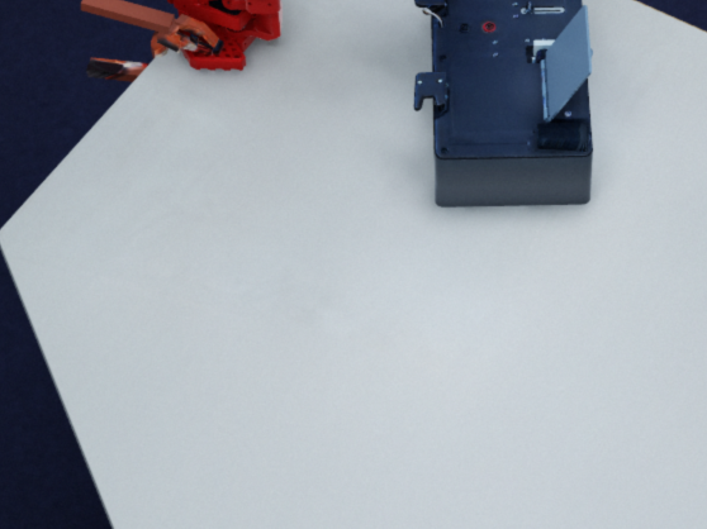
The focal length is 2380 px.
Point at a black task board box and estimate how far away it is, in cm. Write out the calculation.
Location: (490, 91)
Endpoints: (414, 85), (587, 83)
Span in pixels = √((587 - 414)² + (85 - 83)²) = 173 px
True span ≈ 17.6 cm
Depth = focal length × true span / span in pixels = 2380 × 17.6 / 173 = 242.1 cm
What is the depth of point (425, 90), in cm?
234.2
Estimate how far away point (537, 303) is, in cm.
230.6
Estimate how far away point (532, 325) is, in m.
2.29
